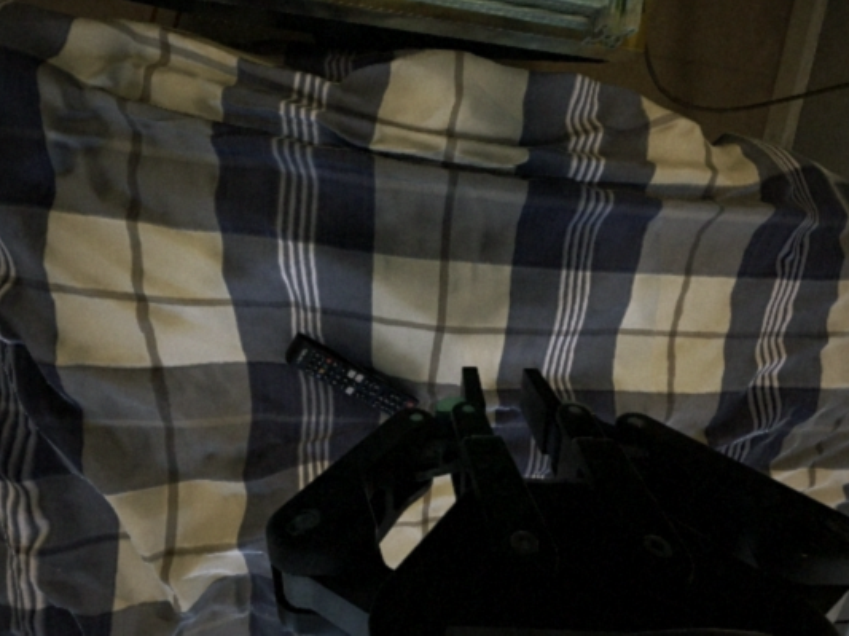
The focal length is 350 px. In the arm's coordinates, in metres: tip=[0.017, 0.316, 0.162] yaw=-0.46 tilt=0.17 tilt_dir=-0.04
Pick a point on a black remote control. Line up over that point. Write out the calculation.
Black remote control: at (322, 367)
Spot straight below the gripper: (433, 304)
Gap right in the image ≈ -0.127 m
Gap up in the image ≈ -0.079 m
Image right, in the arm's axes = (cos(yaw), sin(yaw)) = (cos(-0.46), sin(-0.46)) = (0.896, -0.444)
Image up, in the arm's axes = (-sin(yaw), cos(yaw)) = (0.444, 0.896)
Move = gap right × image right + gap up × image up = -0.127 × (0.896, -0.444) + (-0.079) × (0.444, 0.896) = (-0.149, -0.014) m
Target = tip + move = (0.017, 0.316) + (-0.149, -0.014) = (-0.132, 0.302) m
Length of the move = √((-0.149)² + (-0.014)²) = 0.150 m
Lined up to begin with (within 0.02 m)? 0.150 ≥ 0.02, so no
